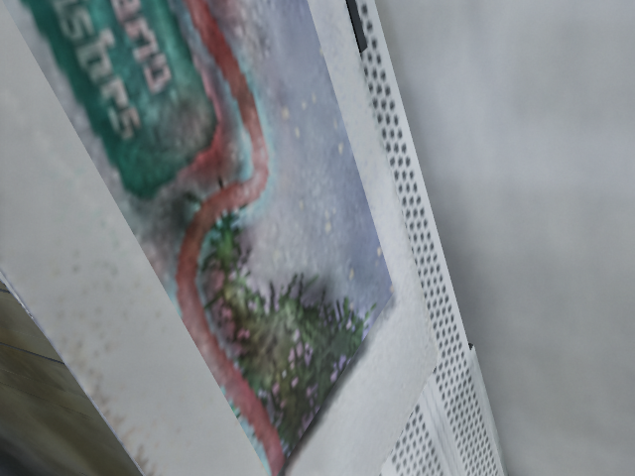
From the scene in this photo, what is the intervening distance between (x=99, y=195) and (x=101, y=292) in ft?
0.061

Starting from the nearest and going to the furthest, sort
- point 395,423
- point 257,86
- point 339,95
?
1. point 257,86
2. point 339,95
3. point 395,423

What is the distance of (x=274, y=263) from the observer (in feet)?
0.570

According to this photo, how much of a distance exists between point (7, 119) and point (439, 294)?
187mm

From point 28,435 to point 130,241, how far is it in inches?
9.51

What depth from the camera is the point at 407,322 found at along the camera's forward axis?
0.782 ft

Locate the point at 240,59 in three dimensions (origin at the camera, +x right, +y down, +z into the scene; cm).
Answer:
(-1.8, -4.1, 15.7)

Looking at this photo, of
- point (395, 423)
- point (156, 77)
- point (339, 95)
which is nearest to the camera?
point (156, 77)

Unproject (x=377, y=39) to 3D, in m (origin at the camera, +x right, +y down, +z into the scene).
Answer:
(0.019, -0.062, 0.212)

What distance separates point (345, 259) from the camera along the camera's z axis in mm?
202

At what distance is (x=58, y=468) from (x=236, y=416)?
0.227 m

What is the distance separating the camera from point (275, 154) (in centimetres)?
17.1

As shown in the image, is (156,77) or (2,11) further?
(156,77)

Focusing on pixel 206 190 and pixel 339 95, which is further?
pixel 339 95

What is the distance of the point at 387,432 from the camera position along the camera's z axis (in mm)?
233

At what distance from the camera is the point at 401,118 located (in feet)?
0.750

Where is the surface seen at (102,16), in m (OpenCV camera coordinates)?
(-0.040, -0.041, 0.126)

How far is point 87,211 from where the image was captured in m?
0.127

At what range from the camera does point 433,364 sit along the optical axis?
0.259m

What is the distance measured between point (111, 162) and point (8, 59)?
26mm

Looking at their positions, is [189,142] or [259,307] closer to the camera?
[189,142]

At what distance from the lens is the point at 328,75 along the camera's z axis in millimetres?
187

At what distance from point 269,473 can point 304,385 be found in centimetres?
2.5
